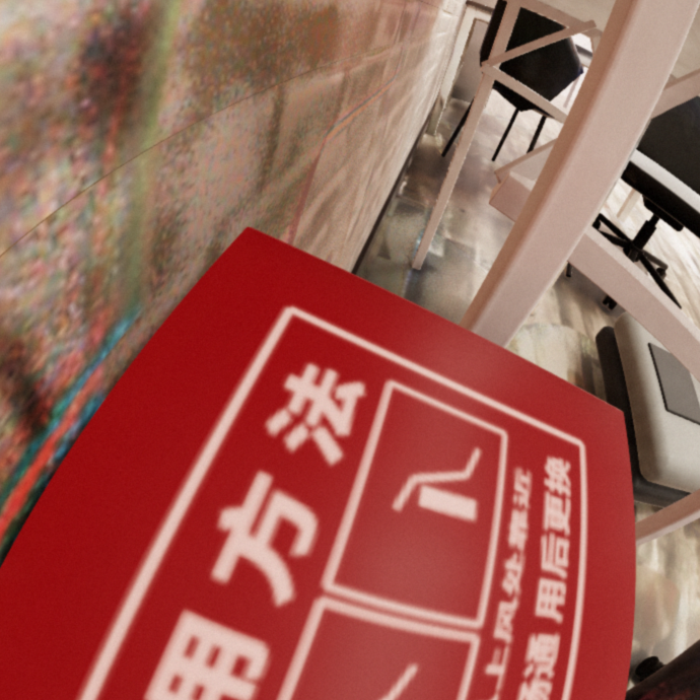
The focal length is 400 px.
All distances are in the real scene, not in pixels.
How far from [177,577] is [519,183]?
22.0 cm

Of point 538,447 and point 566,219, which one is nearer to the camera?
point 538,447

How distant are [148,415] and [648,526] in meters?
0.528

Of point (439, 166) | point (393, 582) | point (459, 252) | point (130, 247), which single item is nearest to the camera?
point (393, 582)

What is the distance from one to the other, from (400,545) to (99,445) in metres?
0.077

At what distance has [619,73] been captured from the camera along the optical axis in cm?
9.6

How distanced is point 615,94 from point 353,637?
0.188 meters

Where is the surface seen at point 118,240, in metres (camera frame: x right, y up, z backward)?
(-0.070, 0.032, -0.103)

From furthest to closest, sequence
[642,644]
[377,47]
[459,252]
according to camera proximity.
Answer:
[459,252]
[642,644]
[377,47]

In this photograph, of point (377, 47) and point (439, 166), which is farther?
point (439, 166)

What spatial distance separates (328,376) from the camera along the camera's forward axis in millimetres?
115

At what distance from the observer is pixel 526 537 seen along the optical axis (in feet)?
0.339

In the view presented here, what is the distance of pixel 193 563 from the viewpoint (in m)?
0.074

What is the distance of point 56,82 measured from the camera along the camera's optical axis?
5.4cm

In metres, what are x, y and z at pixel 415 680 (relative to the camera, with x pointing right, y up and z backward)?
(0.016, -0.079, -0.072)

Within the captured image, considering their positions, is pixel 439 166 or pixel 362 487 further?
pixel 439 166

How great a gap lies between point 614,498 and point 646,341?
89.7 centimetres

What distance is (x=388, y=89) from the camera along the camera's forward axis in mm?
433

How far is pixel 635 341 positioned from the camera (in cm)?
78.7

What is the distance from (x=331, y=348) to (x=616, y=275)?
18.3 cm

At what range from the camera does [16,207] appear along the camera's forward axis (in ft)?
0.200

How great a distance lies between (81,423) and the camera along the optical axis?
0.114 meters

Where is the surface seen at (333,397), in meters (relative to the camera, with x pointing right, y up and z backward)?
(-0.005, -0.013, -0.111)
